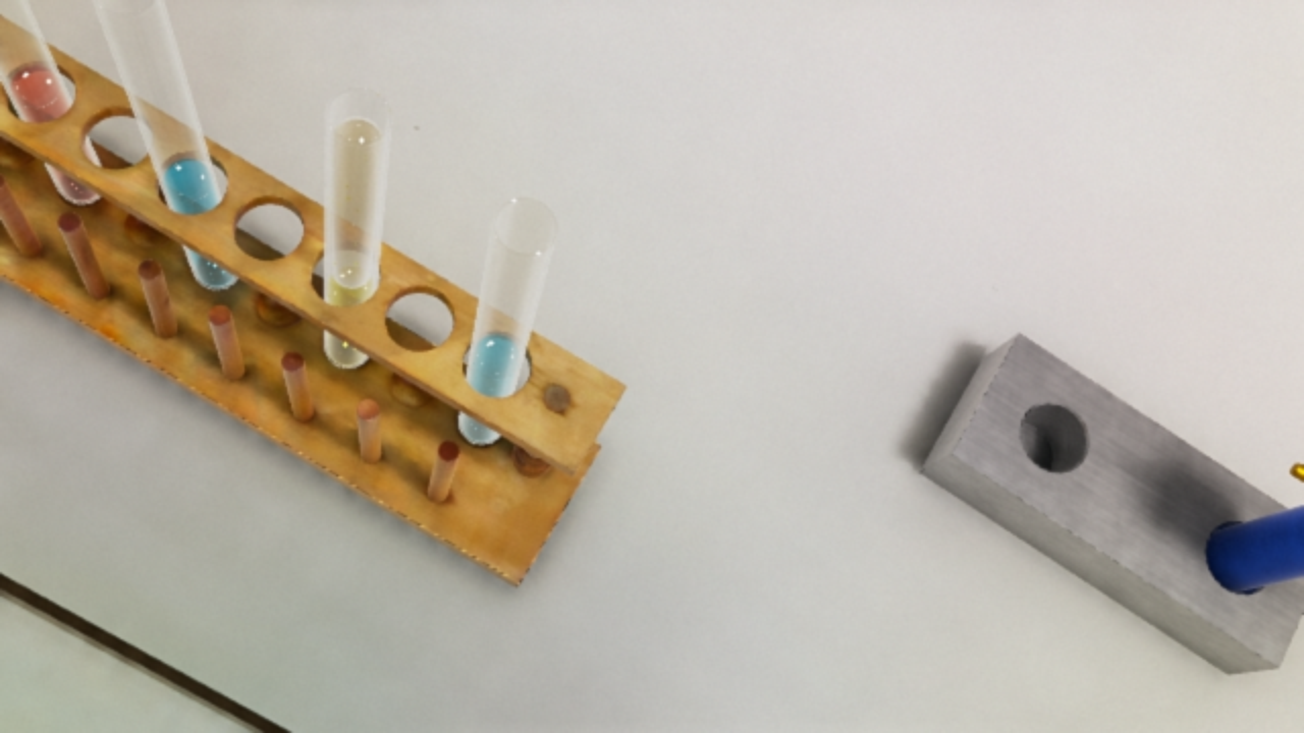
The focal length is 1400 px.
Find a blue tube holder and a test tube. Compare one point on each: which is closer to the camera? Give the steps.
Blue tube holder: pixel (1243, 562), depth ~ 52.5 cm
Test tube: pixel (506, 273), depth ~ 38.2 cm
Compare the depths: 38.2 < 52.5
Answer: test tube
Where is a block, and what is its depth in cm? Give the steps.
Pixel: (1123, 491)
Edges: (1085, 582), (1180, 437)
Apparent size = sqrt((1180 - 1085)**2 + (582 - 437)**2) = 173 px
Actual size ~ 6.9 cm
Distance = focal length * actual size / apparent size = 1400 * 6.9 / 173 = 55.8 cm
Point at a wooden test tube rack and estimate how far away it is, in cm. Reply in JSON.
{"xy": [498, 518], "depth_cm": 52.1}
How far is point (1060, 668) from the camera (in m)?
0.558
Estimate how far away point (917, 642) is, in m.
0.551
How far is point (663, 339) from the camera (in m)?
0.567
